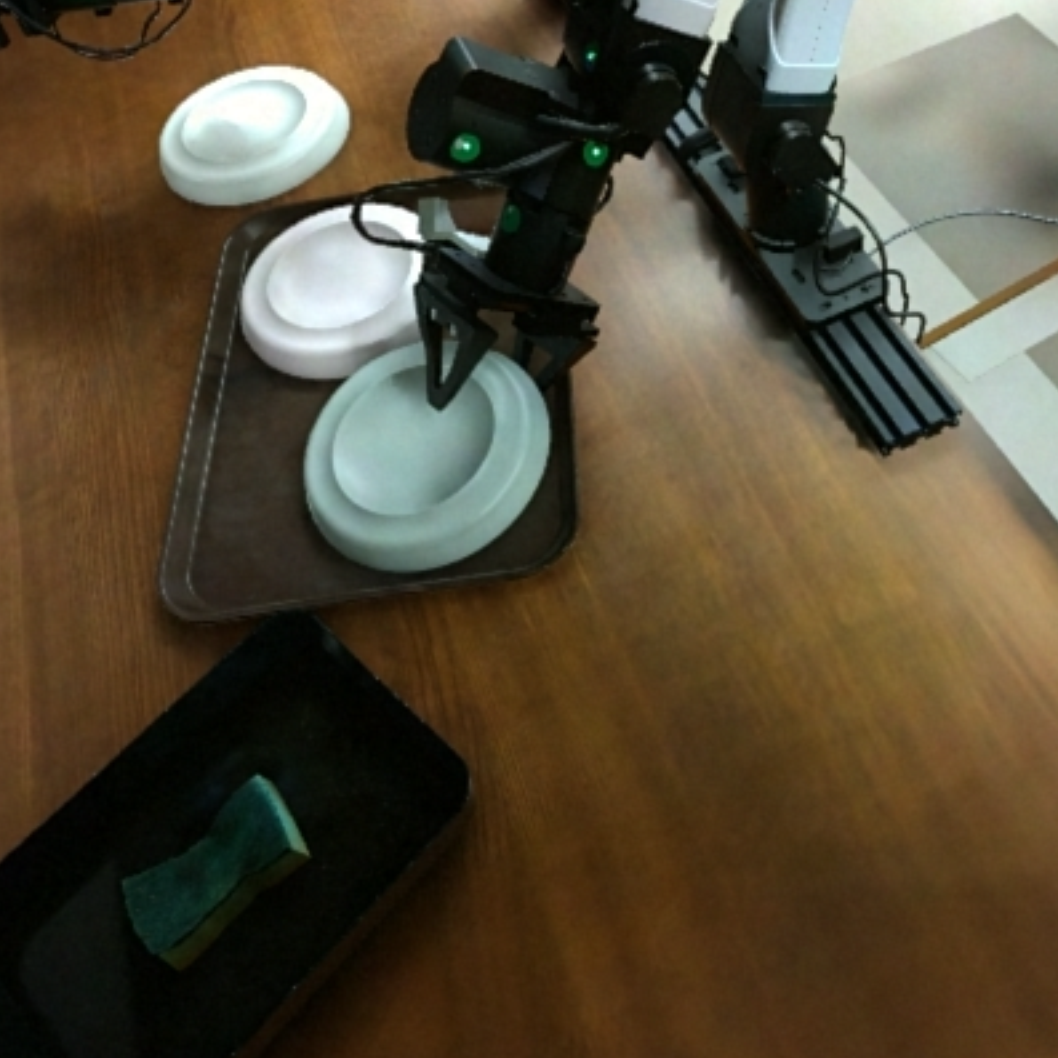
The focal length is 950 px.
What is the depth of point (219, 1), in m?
1.058
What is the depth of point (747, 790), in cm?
55.4
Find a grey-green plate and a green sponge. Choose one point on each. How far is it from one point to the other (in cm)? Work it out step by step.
Grey-green plate: at (406, 518), depth ≈ 63.9 cm
Green sponge: at (259, 840), depth ≈ 53.8 cm
Difference across the image ≈ 19.0 cm
Depth difference = 63.9 − 53.8 = 10.1 cm
Total distance = √(difference across the image² + depth difference²) = √(19.0² + 10.1²) = 21.5 cm
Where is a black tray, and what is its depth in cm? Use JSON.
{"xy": [46, 928], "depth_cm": 54.8}
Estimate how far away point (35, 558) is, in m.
0.692
